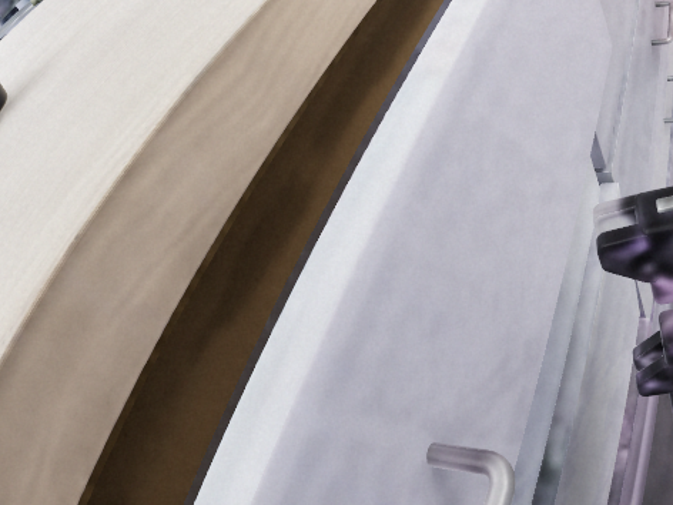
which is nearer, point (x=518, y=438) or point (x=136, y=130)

Point (x=136, y=130).

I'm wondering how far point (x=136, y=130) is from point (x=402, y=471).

124 mm.

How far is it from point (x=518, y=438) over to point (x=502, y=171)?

113 mm.

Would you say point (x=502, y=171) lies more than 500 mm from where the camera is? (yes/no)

No.

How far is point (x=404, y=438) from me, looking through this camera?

180 mm.

